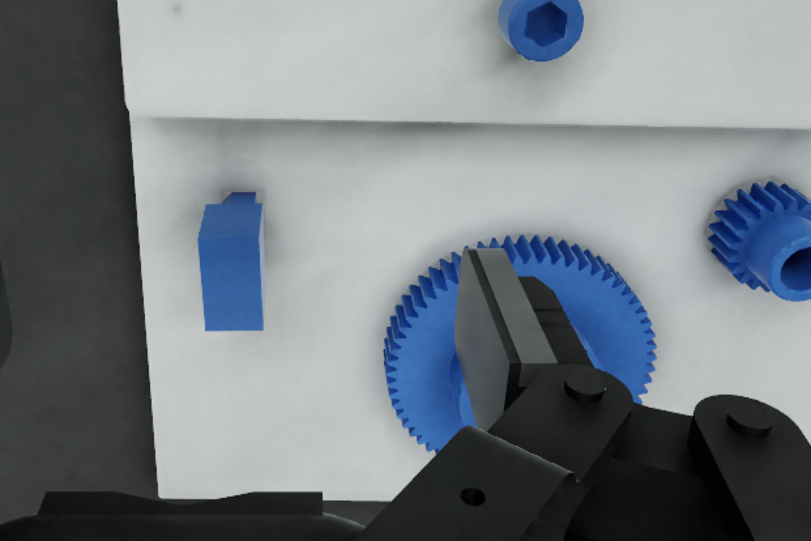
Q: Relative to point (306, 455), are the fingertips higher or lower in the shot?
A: Higher.
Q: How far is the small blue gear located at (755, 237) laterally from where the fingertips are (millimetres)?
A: Right 109 millimetres.
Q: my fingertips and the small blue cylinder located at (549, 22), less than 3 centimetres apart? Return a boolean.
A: False
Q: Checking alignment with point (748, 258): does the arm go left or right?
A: Right.
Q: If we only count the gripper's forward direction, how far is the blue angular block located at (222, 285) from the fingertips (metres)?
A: 0.006 metres.
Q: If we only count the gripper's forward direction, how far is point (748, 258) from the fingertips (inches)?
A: 0.8 inches.
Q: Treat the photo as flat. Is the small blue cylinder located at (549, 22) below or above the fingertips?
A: Above.
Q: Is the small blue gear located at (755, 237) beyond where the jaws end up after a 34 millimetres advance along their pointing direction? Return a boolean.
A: False
